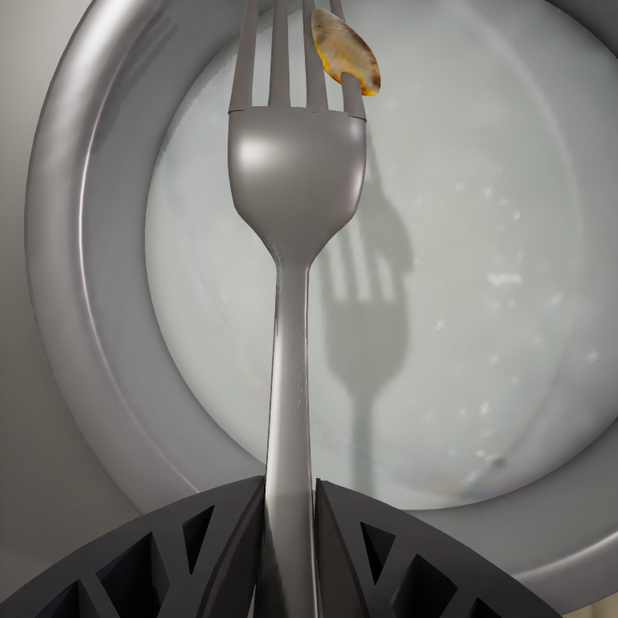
Of the metal fork located at 319,184 and point 430,173, nearest the camera position is the metal fork located at 319,184.
Of point 364,90 and point 104,610, nearest the camera position is point 104,610.
Of point 69,71 and point 524,332, nearest the camera position is point 69,71.
distance from point 143,298 to point 560,56 is roughly 12.8 cm
